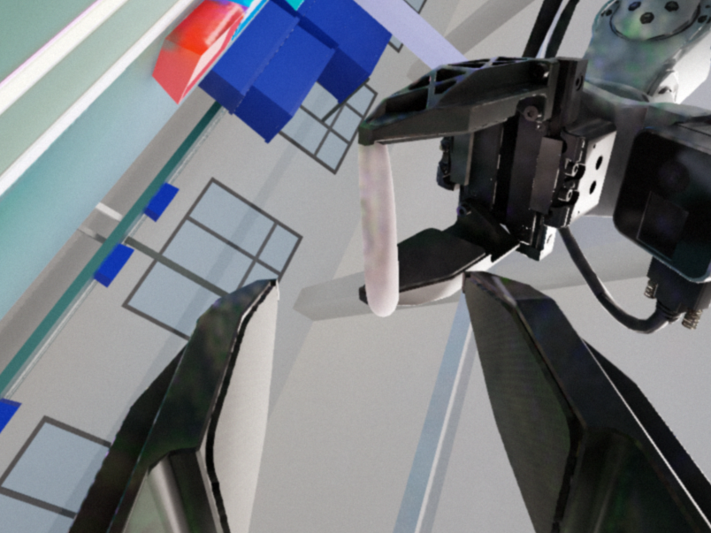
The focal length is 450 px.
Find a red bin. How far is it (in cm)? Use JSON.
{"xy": [173, 53], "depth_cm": 69.4}
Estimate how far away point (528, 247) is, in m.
0.183
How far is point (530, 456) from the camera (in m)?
0.069
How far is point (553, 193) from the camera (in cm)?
16.5
